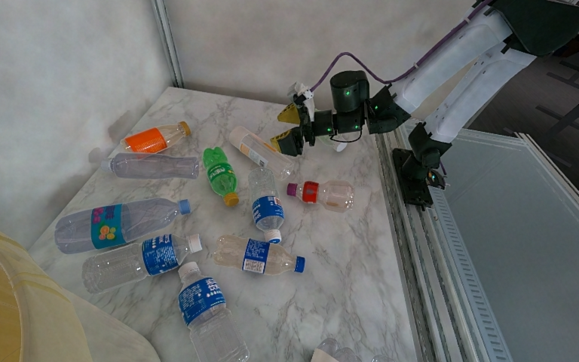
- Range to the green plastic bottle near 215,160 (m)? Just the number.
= 0.538
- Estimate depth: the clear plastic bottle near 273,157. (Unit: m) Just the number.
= 0.566
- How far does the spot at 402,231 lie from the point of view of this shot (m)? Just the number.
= 0.565
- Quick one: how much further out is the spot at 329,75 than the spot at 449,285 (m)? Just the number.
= 0.316
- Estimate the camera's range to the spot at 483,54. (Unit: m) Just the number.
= 0.421
